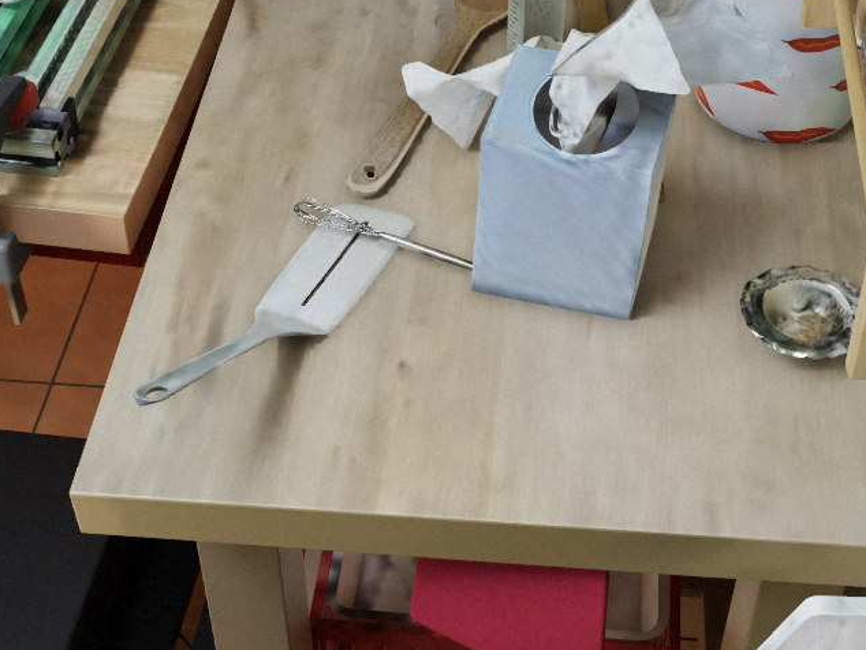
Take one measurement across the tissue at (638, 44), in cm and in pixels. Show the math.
True size ≈ 12.2 cm
Endpoints: (552, 71), (741, 13)
Size in pixels = √((741 − 552)² + (71 − 13)²) = 198 px
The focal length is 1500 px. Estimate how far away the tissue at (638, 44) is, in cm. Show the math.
Distance = focal length × true size / size in pixels = 1500 × 12.2 / 198 = 92.4 cm
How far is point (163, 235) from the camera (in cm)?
110.4
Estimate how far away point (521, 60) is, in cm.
103.3
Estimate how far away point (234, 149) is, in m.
1.174
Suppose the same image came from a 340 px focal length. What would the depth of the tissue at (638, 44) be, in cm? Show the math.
Distance = focal length × true size / size in pixels = 340 × 12.2 / 198 = 20.9 cm
